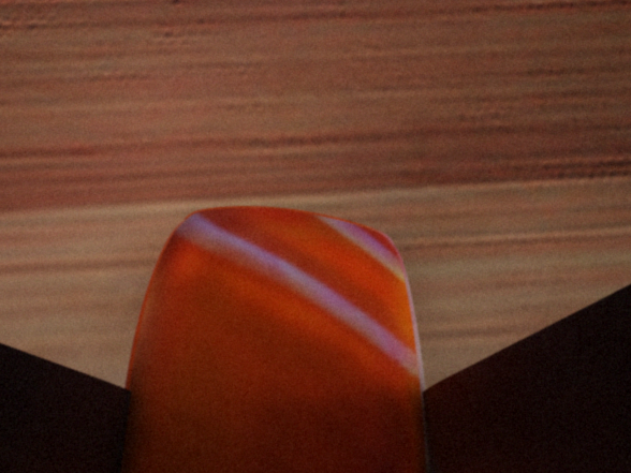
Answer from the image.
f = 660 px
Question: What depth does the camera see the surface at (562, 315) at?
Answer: 118 mm

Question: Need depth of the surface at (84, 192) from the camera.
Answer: 128 mm

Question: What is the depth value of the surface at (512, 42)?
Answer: 148 mm

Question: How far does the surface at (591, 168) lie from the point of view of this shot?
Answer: 132 mm

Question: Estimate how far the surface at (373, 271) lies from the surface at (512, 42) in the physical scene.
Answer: 96 mm

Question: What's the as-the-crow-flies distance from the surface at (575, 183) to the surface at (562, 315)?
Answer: 29 mm

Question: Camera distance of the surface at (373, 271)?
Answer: 73 mm

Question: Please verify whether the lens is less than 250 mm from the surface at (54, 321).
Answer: Yes

